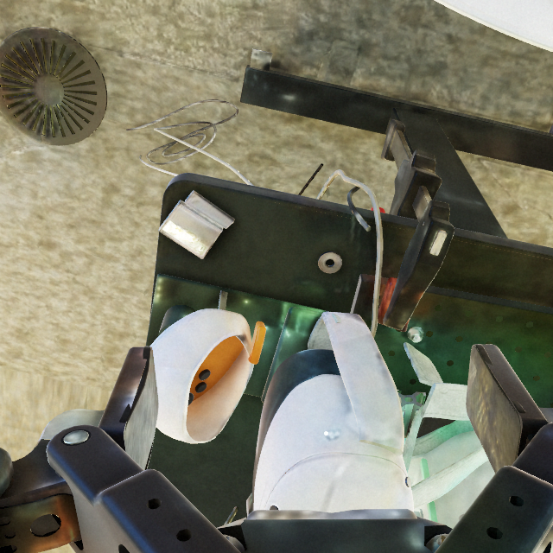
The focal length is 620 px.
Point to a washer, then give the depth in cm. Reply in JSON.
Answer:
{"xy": [336, 263], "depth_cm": 48.9}

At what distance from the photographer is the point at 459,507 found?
46.9 centimetres

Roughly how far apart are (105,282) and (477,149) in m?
0.824

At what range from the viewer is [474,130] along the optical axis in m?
1.111

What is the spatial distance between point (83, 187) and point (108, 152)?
9.8 cm

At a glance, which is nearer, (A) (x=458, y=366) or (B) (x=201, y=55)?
(A) (x=458, y=366)

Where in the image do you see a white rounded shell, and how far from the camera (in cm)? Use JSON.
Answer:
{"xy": [189, 405], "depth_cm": 45.8}

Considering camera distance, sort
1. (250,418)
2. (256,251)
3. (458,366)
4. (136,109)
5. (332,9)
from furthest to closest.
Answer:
1. (136,109)
2. (332,9)
3. (250,418)
4. (458,366)
5. (256,251)

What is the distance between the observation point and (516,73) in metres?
1.114

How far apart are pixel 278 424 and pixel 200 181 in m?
0.196

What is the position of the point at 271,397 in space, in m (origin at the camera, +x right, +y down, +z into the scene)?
(-0.003, 0.079, 0.400)

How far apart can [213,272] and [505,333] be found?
0.798 feet

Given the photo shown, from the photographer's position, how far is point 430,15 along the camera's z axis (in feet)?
3.512

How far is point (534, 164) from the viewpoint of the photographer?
113.8 centimetres

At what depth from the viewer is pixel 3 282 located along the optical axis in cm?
138.0

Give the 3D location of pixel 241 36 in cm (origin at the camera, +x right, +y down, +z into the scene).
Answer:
(-6.3, -42.8, 110.0)

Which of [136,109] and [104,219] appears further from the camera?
[104,219]

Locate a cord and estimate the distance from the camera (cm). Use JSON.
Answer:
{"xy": [320, 195], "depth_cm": 58.9}

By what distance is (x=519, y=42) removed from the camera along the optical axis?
108.7 centimetres

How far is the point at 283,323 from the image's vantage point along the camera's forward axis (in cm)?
51.6
